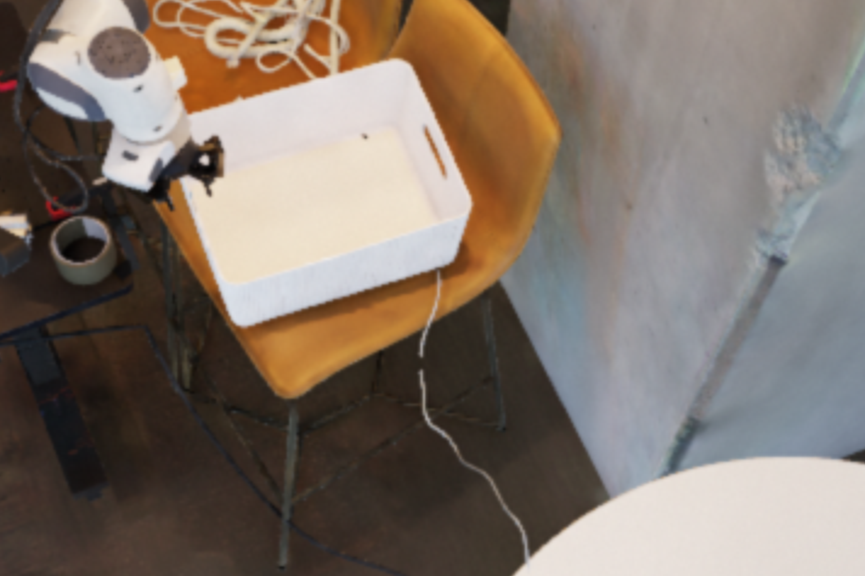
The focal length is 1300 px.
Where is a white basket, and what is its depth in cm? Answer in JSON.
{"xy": [346, 215], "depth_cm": 203.3}
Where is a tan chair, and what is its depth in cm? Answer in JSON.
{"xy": [504, 159], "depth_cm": 192.7}
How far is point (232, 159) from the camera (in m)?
2.026
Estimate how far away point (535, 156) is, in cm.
184.6
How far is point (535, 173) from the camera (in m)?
1.865
